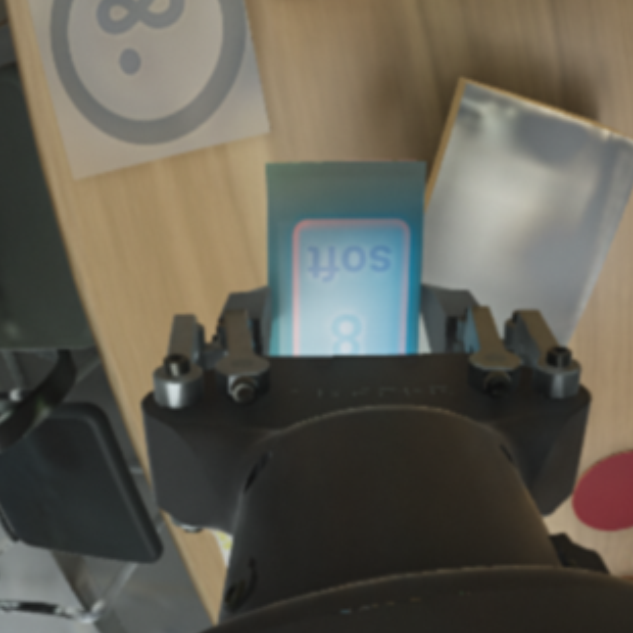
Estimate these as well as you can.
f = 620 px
less depth (the red round coaster at pixel (611, 489) vs the visitor chair at pixel (66, 484)) - The red round coaster
distance from the red round coaster at pixel (611, 489) to pixel (462, 119) - 0.339 m
farther one between pixel (76, 513) and pixel (76, 127) - Pixel (76, 513)
est. distance the visitor chair at pixel (66, 484) to pixel (137, 550) - 0.201 m
